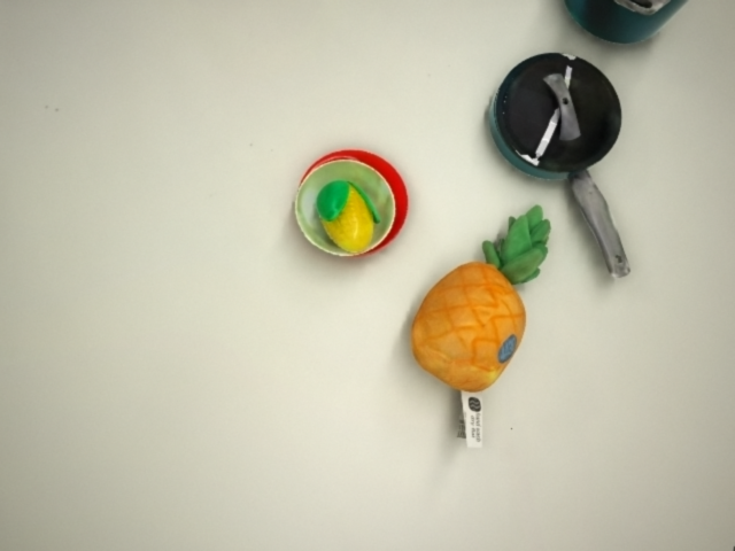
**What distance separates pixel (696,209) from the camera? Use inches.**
22.4 inches.

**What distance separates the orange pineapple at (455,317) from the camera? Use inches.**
18.0 inches.

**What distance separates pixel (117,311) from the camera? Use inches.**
20.4 inches.

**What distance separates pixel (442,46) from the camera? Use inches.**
23.0 inches.

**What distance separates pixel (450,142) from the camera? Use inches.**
22.3 inches.

